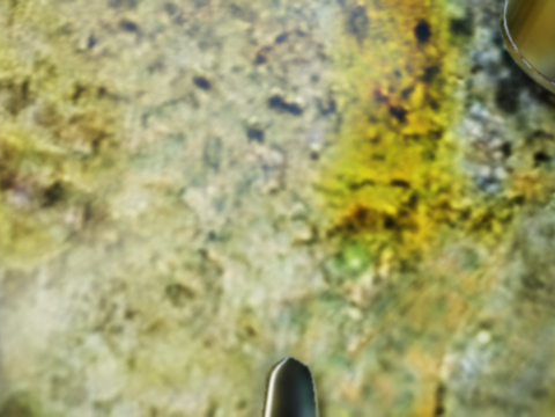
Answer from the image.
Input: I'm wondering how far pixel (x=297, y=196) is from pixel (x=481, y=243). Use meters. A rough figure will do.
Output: approximately 0.07m
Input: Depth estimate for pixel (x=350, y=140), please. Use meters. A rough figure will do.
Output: approximately 0.23m
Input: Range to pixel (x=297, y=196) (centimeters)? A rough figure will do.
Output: approximately 22cm
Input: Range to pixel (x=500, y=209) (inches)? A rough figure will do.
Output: approximately 9in
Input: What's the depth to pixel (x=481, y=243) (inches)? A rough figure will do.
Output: approximately 8in
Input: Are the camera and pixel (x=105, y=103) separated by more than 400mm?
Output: no
